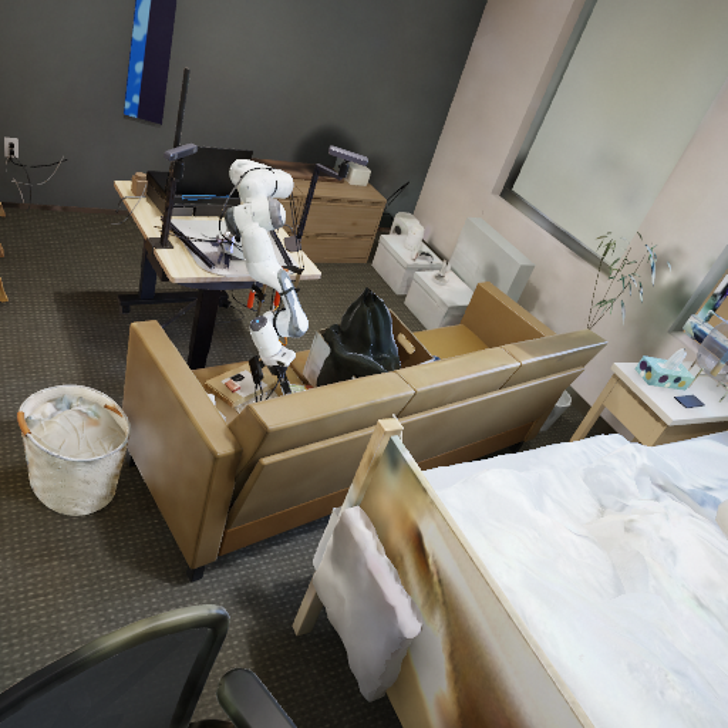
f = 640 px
which is deeper the spot at [100, 323] or the laundry basket at [57, 425]
Answer:
spot at [100, 323]
Looking at this photo, what's the depth of the spot at [322, 572] in metres? Round it.
Answer:
1.9
So how far away from us is the sofa back cushion at [478, 376] in this picture in metres? Round it.
Answer:
2.4
Estimate the camera's range to the spot at [489, 653]. I need it in metres. Round it.
Answer:
1.4
Next, the distance between the laundry basket at [57, 425] and the sofa back cushion at [478, 376]. I need it in metres. Round it.
Answer:
1.5
